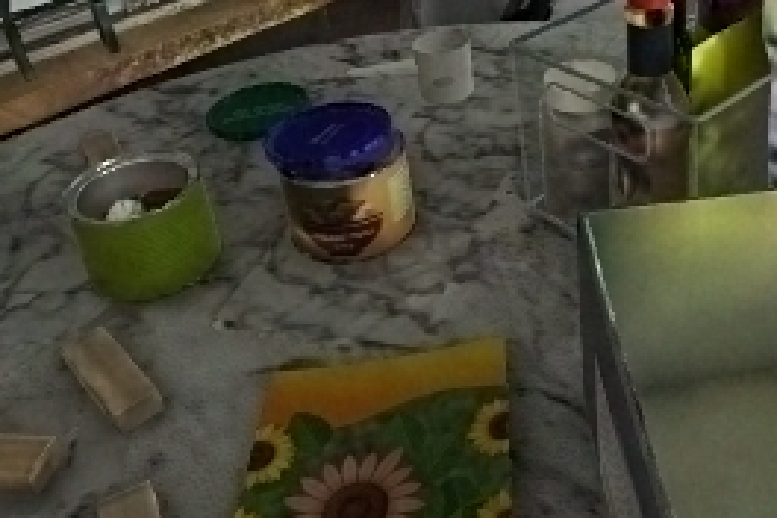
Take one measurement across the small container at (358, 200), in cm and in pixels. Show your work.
Real size: about 8.2 cm
Endpoints: (288, 223), (408, 185)
Size in the image = sqrt((408 - 288)^2 + (223 - 185)^2) = 126 px
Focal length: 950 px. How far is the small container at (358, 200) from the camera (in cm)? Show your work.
Depth = focal length * real size / size in the image = 950 * 8.2 / 126 = 61.8 cm
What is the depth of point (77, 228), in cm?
57.4
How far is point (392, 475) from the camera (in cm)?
45.2
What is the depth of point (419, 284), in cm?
59.2
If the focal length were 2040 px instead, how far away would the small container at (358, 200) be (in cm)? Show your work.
Depth = focal length * real size / size in the image = 2040 * 8.2 / 126 = 132.8 cm
